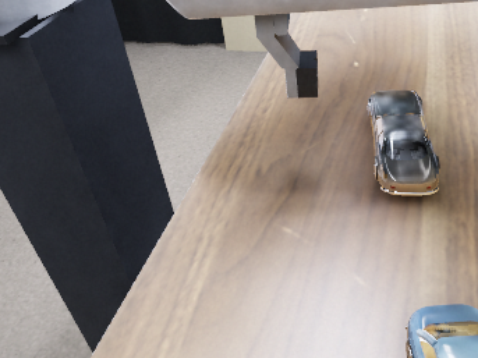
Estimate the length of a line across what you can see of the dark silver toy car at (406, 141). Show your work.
Physical size ≈ 2.6 cm
Edges: (373, 145), (430, 139)
Size in pixels = √((430 − 373)² + (145 − 139)²) = 57 px
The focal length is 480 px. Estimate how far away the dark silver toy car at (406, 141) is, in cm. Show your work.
Depth = focal length × physical size ÷ size in pixels = 480 × 2.6 ÷ 57 = 21.9 cm
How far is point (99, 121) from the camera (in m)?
0.550
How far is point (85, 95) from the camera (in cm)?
52.3
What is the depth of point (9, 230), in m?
1.502
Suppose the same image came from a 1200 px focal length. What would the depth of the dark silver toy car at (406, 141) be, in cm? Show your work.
Depth = focal length × physical size ÷ size in pixels = 1200 × 2.6 ÷ 57 = 54.7 cm
